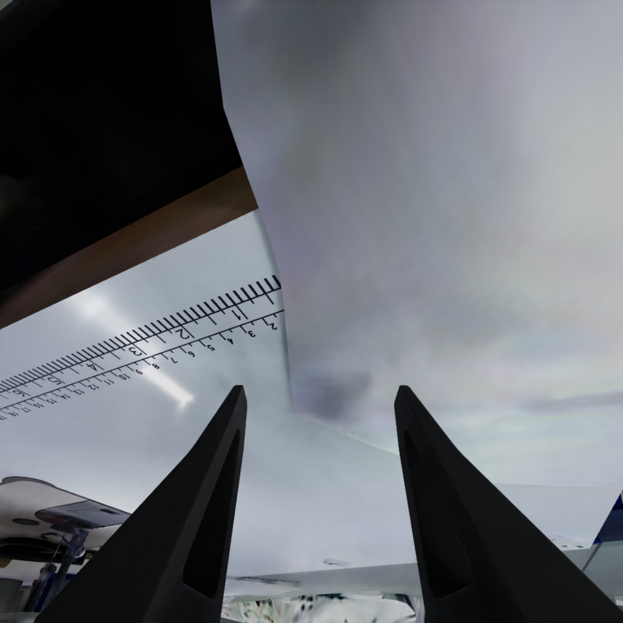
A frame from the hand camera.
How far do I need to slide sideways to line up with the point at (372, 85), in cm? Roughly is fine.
1cm right
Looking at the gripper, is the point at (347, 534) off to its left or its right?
right
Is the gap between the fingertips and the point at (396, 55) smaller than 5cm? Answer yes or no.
no
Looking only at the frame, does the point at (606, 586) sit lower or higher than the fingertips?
lower
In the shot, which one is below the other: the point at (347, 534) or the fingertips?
the point at (347, 534)
